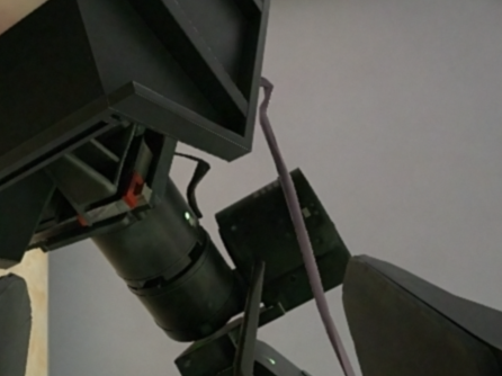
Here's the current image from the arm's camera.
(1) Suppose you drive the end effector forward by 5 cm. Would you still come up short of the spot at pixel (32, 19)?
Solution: Yes.
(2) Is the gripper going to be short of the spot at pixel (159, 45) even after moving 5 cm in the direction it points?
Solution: Yes.
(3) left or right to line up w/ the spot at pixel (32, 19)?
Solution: Left.
